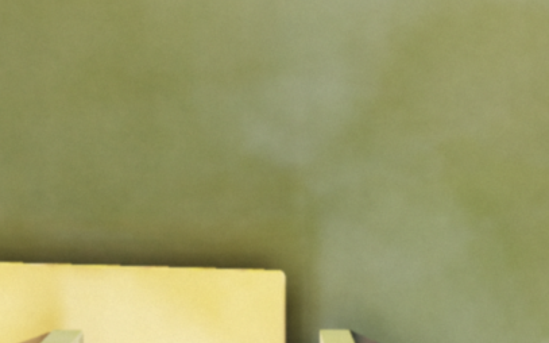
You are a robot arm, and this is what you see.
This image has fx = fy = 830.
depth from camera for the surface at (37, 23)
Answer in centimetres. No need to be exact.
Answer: 20 cm.
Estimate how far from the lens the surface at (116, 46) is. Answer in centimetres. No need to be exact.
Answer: 19 cm.
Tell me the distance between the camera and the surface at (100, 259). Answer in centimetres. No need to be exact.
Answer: 20 cm.
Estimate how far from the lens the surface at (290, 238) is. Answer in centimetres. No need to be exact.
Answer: 19 cm.
